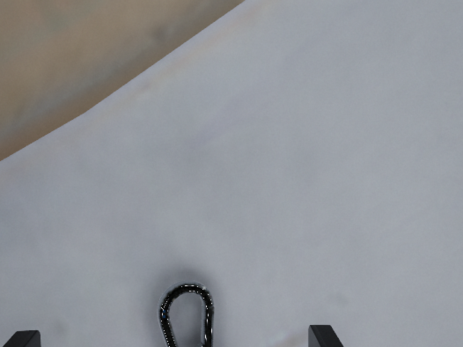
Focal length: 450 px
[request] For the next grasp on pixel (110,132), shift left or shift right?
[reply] left
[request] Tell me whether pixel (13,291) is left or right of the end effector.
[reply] left
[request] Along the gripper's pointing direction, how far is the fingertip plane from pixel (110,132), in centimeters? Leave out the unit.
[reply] 3.0
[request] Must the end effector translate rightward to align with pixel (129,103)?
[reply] nope
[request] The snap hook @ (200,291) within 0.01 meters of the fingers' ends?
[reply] nope
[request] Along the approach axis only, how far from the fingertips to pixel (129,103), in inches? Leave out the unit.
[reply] 1.2
